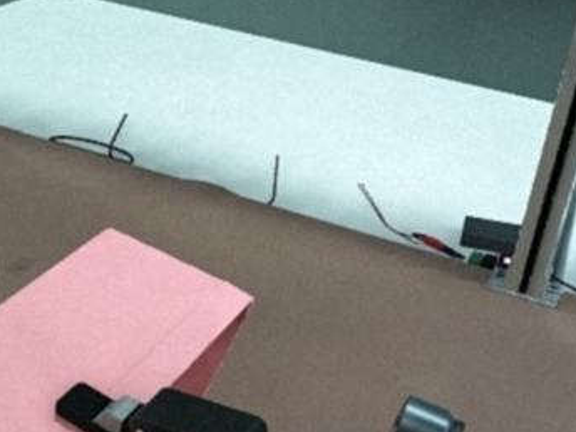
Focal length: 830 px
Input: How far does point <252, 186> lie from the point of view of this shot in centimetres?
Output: approx. 115.9 cm
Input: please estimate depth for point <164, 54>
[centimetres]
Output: approx. 159.3 cm
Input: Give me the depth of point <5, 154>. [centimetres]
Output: approx. 117.1 cm
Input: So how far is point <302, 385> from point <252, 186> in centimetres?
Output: approx. 42.6 cm
